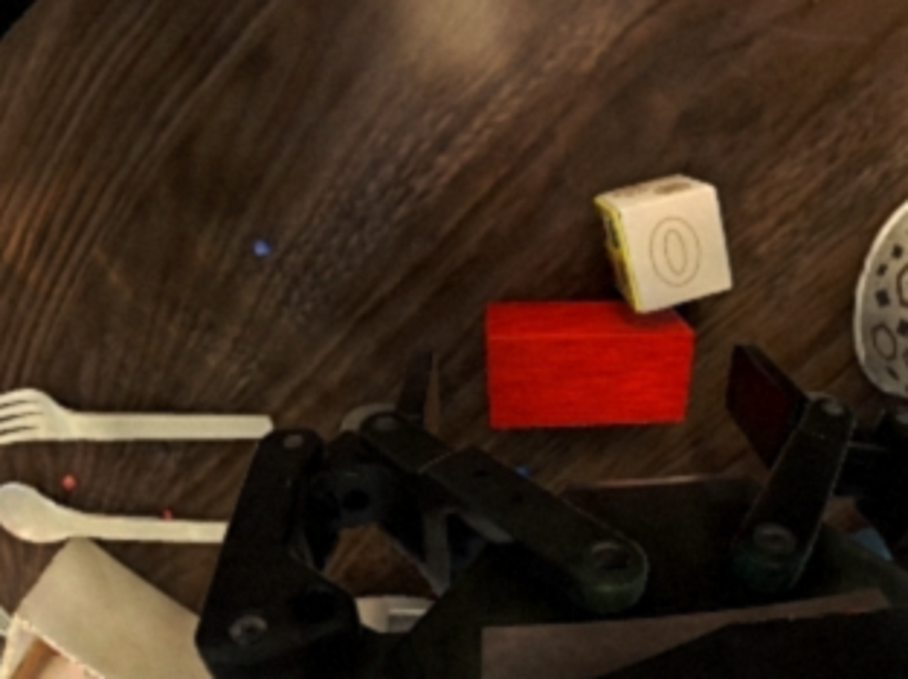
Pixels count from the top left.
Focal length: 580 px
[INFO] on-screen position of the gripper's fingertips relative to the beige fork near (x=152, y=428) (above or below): Above.
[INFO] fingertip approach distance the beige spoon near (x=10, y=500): 0.9 cm.
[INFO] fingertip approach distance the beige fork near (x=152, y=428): 0.9 cm.
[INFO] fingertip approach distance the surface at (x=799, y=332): 1.8 cm.
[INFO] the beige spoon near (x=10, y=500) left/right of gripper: Left.
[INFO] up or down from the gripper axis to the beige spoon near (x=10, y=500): Down.
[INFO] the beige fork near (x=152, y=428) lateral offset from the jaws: Left: 15.7 cm.
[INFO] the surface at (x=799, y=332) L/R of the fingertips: Right.
